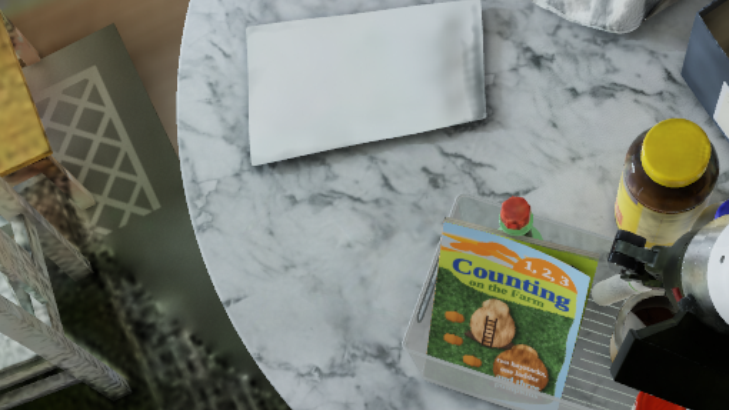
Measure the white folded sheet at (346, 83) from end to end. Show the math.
Actual size ≈ 24.0 cm
Endpoints: (248, 96), (483, 67)
Apparent size = sqrt((483 - 248)^2 + (96 - 67)^2) = 237 px
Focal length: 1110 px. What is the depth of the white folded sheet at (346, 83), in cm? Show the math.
Distance from the camera = focal length * actual size / apparent size = 1110 * 24.0 / 237 = 112.4 cm
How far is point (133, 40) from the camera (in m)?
2.02
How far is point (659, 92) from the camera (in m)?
1.11
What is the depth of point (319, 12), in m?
1.16
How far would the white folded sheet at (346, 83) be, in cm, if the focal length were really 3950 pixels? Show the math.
Distance from the camera = focal length * actual size / apparent size = 3950 * 24.0 / 237 = 400.0 cm
